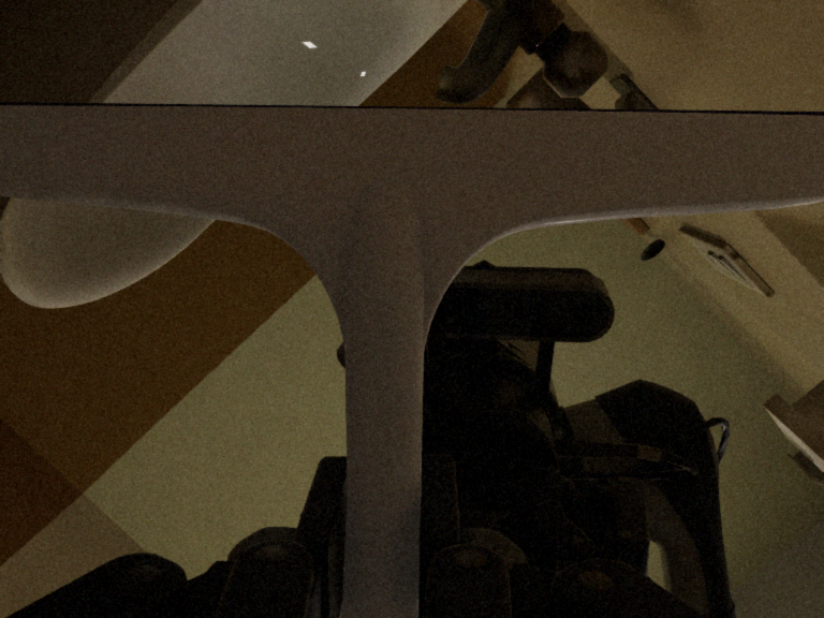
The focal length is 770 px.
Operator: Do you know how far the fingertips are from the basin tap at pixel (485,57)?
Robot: ~38.8 cm.
